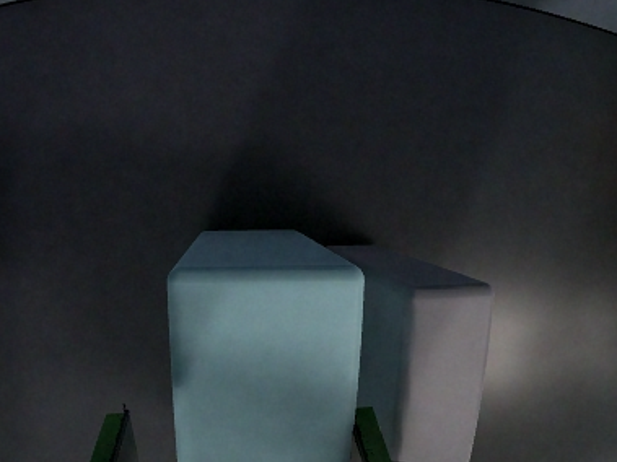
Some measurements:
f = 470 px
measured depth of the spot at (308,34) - 25.0 centimetres
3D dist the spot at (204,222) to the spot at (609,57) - 31.6 centimetres
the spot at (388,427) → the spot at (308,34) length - 20.5 centimetres
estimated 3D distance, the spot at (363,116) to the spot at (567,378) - 23.8 centimetres
